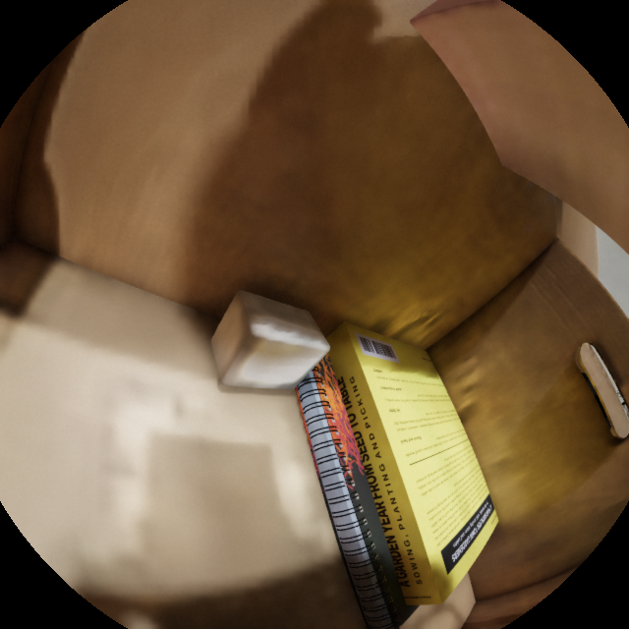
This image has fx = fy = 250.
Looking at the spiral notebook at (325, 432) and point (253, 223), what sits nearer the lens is point (253, 223).
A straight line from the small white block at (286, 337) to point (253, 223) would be 2 inches long.
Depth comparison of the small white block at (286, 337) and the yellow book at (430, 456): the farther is the yellow book.
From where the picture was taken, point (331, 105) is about 3 inches away.
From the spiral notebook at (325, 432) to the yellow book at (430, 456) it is 3 inches.
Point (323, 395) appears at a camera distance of 6 inches.
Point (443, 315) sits 9 inches from the camera.
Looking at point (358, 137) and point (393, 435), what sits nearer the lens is point (358, 137).
